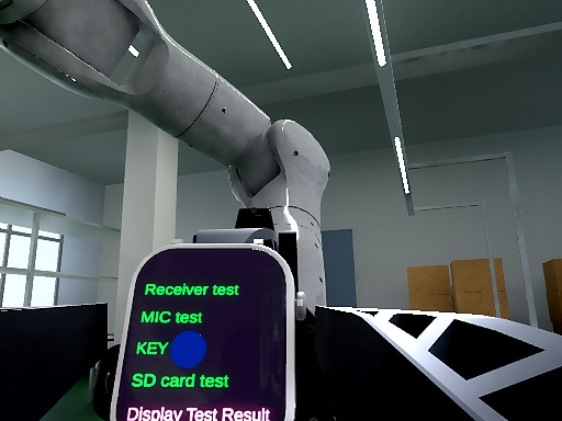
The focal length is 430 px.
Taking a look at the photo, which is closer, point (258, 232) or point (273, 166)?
point (258, 232)

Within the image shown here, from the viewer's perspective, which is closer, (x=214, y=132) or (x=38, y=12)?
(x=38, y=12)

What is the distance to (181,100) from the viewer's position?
46.4cm

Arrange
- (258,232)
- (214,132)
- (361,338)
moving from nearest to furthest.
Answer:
1. (361,338)
2. (258,232)
3. (214,132)

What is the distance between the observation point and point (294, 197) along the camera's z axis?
481 millimetres

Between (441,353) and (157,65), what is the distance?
1.490 feet

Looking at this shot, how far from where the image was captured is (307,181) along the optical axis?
513 mm

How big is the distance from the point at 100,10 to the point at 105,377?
34.1cm

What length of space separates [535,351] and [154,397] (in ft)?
0.221

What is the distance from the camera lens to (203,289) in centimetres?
9.3

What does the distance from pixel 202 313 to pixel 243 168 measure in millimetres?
463

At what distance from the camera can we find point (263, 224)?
8.08 inches

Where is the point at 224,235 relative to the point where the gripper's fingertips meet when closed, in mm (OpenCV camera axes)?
(1, -27, 15)

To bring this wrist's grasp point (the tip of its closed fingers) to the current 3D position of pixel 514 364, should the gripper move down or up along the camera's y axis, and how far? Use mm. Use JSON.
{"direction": "up", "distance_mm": 18}

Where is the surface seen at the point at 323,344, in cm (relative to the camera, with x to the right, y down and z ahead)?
(0.9, 2.8, 8.8)

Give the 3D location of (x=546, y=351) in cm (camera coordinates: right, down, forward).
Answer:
(2.8, 1.5, 4.6)

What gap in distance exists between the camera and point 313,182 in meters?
0.521

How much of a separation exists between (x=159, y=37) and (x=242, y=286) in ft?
1.380

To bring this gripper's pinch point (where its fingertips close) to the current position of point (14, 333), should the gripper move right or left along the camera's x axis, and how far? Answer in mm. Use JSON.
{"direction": "left", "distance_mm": 27}

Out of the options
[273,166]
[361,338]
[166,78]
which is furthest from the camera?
[273,166]

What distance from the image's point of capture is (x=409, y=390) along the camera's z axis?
0.139 feet

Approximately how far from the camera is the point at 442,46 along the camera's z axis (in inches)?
64.12

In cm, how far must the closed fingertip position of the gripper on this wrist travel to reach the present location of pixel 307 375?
9.6

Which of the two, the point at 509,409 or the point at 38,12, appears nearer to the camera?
the point at 509,409

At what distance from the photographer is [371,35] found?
147.8cm

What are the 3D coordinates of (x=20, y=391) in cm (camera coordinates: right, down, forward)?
(-4.3, 3.0, 7.1)

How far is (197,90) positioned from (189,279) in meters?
0.408
